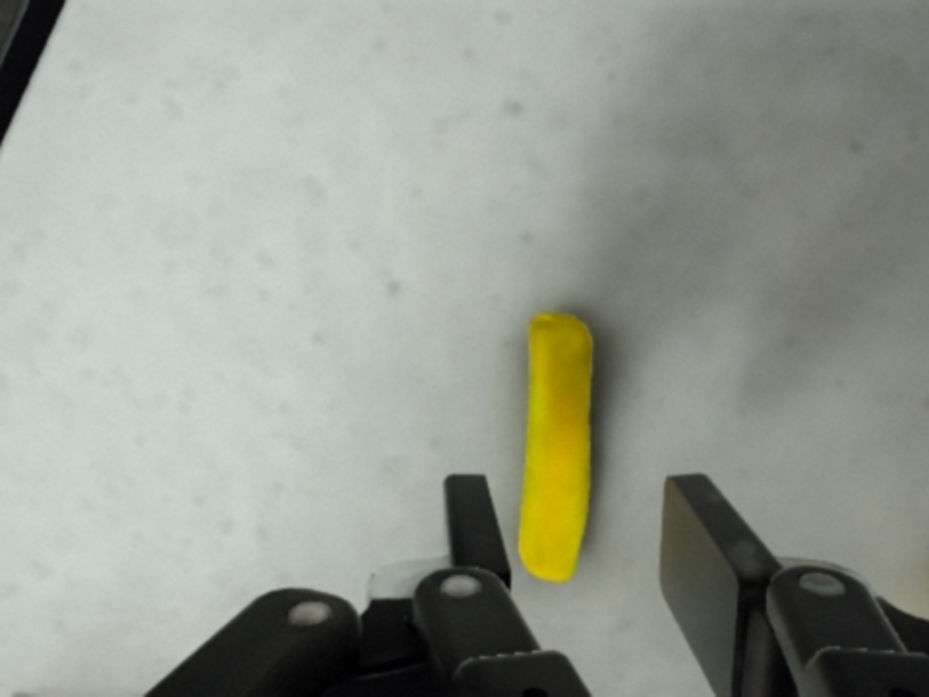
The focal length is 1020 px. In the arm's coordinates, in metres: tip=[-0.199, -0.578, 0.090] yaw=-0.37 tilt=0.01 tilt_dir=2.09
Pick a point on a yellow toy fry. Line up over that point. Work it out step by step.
Yellow toy fry: at (548, 450)
Going straight down, the gripper lands at: (541, 453)
Error right in the image ≈ 0.002 m
Error up in the image ≈ 0.001 m
Image right, in the arm's axes = (cos(yaw), sin(yaw)) = (cos(-0.37), sin(-0.37)) = (0.932, -0.362)
Image up, in the arm's axes = (-sin(yaw), cos(yaw)) = (0.362, 0.932)
Move = error right × image right + error up × image up = 0.002 × (0.932, -0.362) + 0.001 × (0.362, 0.932) = (0.002, 0.000) m
New position = tip + move = (-0.199, -0.578) + (0.002, 0.000) = (-0.197, -0.578) m
Length of the move = √(0.002² + 0.000²) = 0.002 m
Lined up before moving (within 0.02 m)? 0.002 < 0.02, so yes
